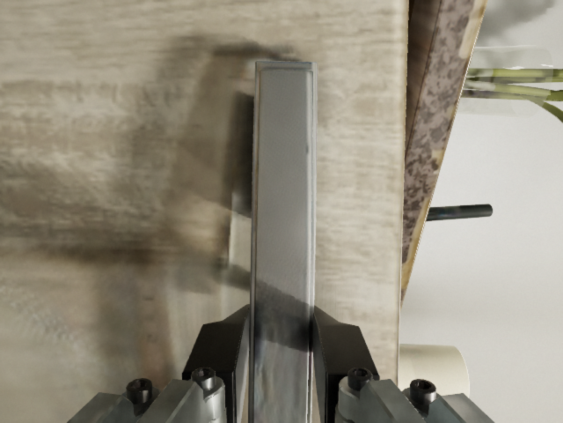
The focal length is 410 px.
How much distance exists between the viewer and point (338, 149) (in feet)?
0.52

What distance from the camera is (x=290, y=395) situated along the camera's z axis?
14.1cm

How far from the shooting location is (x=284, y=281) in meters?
0.14

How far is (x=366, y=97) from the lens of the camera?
0.16 m

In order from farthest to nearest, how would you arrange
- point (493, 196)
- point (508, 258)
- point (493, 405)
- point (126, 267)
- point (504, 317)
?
point (493, 405), point (504, 317), point (508, 258), point (493, 196), point (126, 267)

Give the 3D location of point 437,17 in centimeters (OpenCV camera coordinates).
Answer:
(5.8, -7.2, 15.3)

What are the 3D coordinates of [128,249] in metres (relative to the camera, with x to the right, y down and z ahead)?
(-0.060, 0.015, 0.163)

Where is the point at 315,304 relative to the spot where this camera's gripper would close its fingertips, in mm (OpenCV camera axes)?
(14, -1, 6)

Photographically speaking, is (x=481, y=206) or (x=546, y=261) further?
(x=546, y=261)

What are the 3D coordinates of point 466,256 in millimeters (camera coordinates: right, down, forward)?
(335, 82, 745)

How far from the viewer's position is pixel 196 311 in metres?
0.17

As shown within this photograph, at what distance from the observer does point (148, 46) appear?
156 mm

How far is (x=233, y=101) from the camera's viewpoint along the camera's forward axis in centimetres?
15.8

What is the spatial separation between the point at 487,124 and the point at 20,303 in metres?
0.64

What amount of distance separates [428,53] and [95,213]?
144 millimetres

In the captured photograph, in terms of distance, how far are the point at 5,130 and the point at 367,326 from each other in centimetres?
16.0

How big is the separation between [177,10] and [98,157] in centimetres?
6.3

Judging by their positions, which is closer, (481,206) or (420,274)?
(481,206)

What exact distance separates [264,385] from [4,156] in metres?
0.13

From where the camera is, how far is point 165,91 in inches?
6.20

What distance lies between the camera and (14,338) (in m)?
0.17

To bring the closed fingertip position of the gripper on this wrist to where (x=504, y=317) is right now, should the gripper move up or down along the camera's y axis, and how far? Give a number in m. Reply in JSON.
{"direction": "down", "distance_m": 0.173}

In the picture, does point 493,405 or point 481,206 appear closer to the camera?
point 481,206

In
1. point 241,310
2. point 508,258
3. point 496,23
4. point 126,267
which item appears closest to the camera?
point 241,310

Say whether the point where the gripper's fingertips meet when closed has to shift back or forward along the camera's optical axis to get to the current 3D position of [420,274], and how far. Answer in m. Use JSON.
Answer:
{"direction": "forward", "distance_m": 0.607}

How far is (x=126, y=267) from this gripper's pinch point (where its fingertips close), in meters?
0.06

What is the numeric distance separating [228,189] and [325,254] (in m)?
0.05
